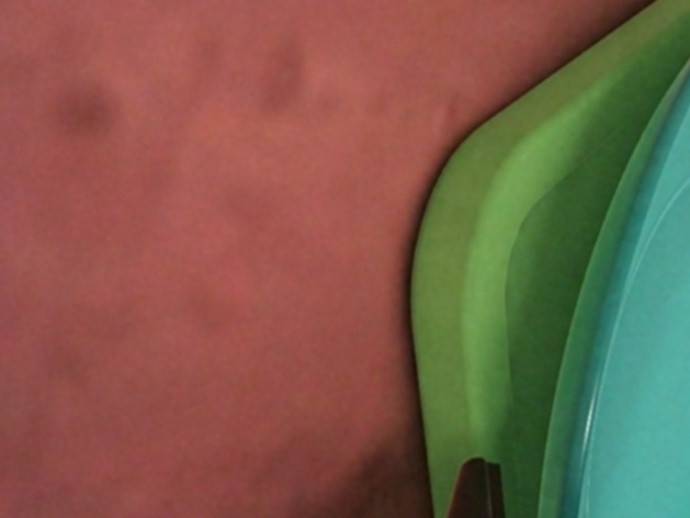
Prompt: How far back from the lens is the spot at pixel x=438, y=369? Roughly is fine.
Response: Maybe 10 centimetres.

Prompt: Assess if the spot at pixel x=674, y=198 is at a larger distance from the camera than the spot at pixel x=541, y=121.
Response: Yes

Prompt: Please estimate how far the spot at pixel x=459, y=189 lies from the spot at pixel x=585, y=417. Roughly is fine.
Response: It's about 2 centimetres.

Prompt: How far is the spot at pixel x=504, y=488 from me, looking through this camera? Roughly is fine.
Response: That's 11 centimetres.

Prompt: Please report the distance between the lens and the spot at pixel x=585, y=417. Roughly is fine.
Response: Roughly 10 centimetres.

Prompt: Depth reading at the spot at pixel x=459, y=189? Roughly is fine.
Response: Close to 10 centimetres.

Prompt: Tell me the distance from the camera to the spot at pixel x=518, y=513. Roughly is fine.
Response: The camera is 11 centimetres from the spot at pixel x=518, y=513.

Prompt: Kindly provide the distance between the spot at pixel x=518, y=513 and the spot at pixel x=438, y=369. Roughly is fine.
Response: Best guess: 2 centimetres.

